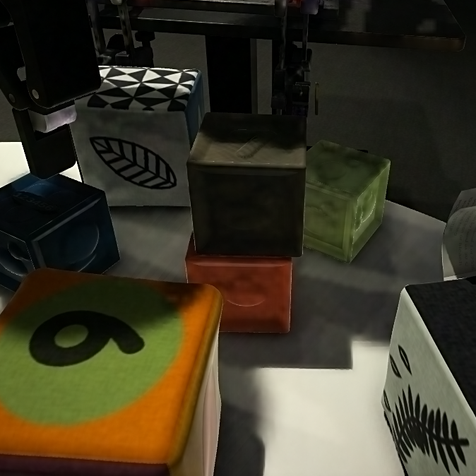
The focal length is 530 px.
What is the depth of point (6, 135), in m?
1.992
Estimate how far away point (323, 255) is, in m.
0.351
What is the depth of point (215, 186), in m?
0.245
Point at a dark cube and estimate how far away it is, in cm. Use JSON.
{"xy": [257, 193], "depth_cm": 24.6}
